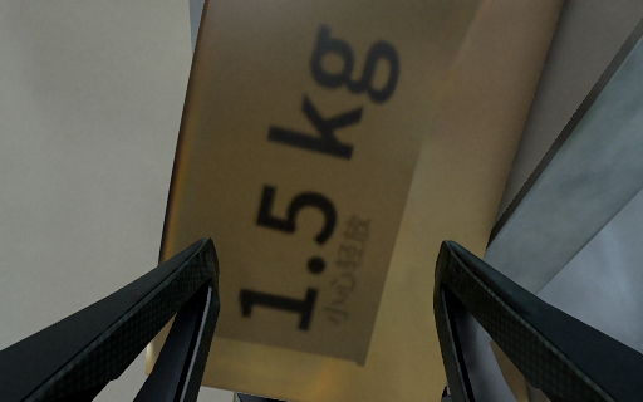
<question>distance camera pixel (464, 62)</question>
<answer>Approximately 5.4 inches</answer>
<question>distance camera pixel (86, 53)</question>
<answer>Approximately 21.0 inches</answer>
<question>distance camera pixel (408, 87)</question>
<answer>Approximately 5.4 inches</answer>
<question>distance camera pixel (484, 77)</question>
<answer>Approximately 5.4 inches</answer>
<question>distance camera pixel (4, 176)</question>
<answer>Approximately 28.9 inches</answer>
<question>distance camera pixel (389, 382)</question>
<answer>Approximately 6.0 inches</answer>
